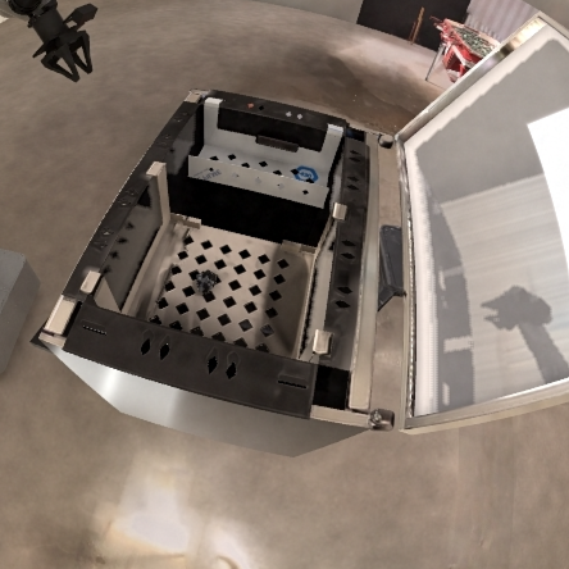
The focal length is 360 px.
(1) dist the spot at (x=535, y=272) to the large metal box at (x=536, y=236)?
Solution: around 3.9 centimetres
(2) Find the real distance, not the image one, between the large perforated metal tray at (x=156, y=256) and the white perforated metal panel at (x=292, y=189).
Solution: around 23.6 centimetres
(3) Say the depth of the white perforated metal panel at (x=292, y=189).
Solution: around 56.4 centimetres
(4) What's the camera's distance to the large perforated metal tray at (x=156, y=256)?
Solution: around 51.3 centimetres
